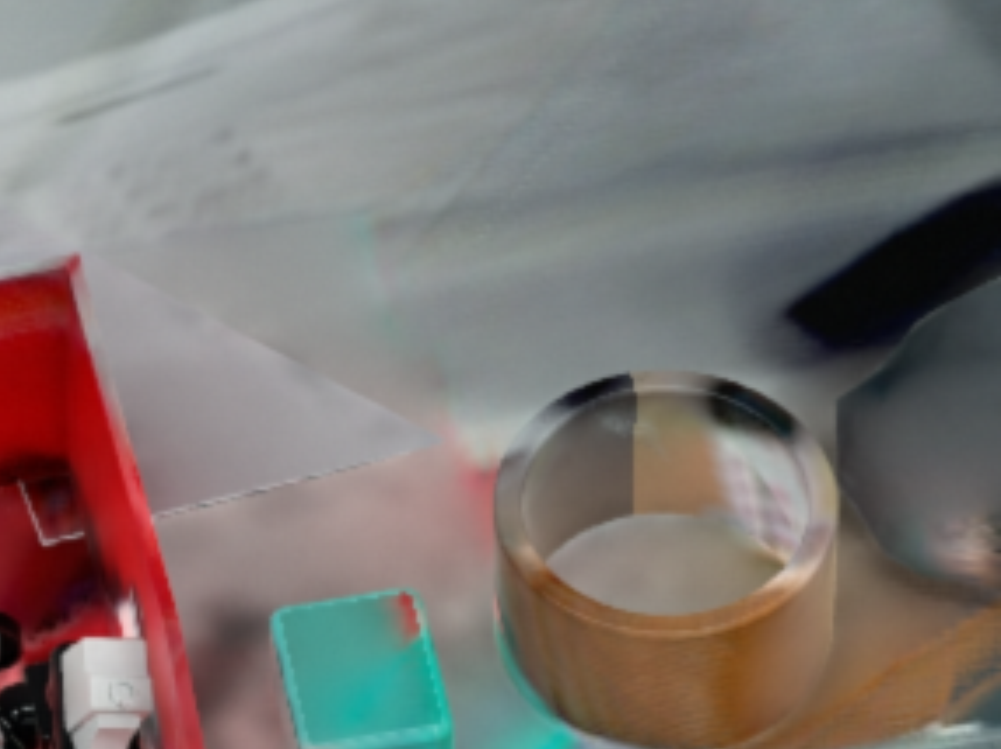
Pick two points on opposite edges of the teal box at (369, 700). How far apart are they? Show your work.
True span ≈ 4.4 cm
Edges: (280, 715), (443, 688)
Apparent span = √((443 − 280)² + (715 − 688)²) = 165 px
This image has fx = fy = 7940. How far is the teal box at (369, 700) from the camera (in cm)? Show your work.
Distance from the camera = focal length × true span / apparent span = 7940 × 4.4 / 165 = 211.7 cm
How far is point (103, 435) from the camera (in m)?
2.124
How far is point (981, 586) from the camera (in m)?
2.155
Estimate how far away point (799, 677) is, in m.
2.129
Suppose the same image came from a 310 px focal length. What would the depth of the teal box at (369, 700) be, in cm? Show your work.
Distance from the camera = focal length × true span / apparent span = 310 × 4.4 / 165 = 8.3 cm
